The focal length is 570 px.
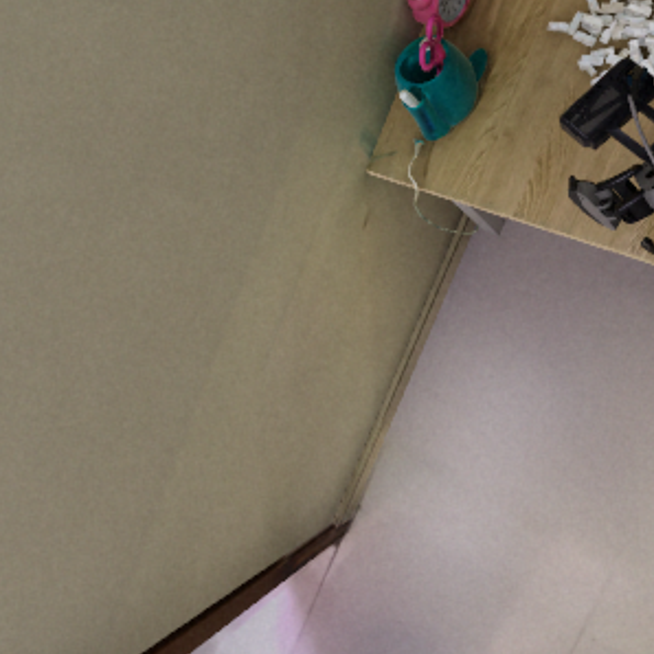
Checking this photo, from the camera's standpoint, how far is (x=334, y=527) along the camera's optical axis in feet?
5.06

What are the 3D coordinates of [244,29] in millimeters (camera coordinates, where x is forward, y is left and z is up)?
(529, 82, 290)

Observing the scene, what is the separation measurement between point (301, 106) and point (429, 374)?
3.391 ft

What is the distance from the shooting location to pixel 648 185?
1.681ft

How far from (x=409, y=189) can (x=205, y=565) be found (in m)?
0.75

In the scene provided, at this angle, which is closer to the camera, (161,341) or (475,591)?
(161,341)

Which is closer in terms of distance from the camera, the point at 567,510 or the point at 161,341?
the point at 161,341

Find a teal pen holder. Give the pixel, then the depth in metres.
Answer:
(446,88), 0.727 metres

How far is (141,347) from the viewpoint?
0.59 metres

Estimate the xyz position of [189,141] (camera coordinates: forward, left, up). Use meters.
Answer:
(0.528, 0.135, 0.181)

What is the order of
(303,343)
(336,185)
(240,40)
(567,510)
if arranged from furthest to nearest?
(567,510) → (303,343) → (336,185) → (240,40)

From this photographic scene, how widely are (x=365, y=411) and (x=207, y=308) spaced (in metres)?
0.80

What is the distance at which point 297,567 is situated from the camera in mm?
1391

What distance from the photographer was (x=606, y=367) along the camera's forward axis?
1399 mm

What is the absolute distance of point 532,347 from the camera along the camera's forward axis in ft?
4.81

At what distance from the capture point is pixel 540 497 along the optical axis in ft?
4.78

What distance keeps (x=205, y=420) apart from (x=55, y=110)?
1.539ft

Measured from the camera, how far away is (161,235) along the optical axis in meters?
0.55
